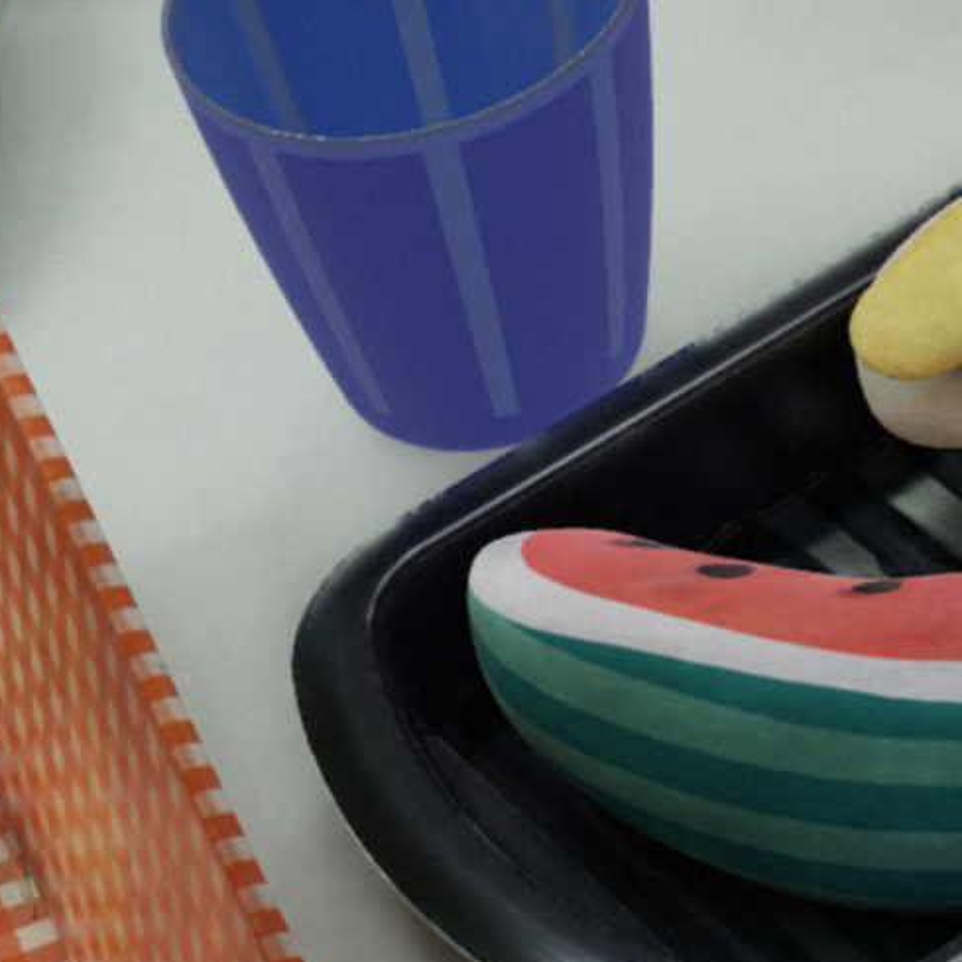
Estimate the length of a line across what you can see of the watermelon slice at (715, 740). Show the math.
Real span ≈ 4.6 cm
Opposite edges: (701, 861), (737, 560)
Span in pixels = sqrt((737 - 701)^2 + (861 - 560)^2) = 303 px
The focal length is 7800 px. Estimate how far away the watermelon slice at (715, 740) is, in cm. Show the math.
Depth = focal length * real span / span in pixels = 7800 * 4.6 / 303 = 118.4 cm
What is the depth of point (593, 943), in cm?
114.9
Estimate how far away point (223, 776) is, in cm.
123.8
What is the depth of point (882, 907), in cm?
117.5
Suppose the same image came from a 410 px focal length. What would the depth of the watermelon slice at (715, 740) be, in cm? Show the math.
Depth = focal length * real span / span in pixels = 410 * 4.6 / 303 = 6.2 cm
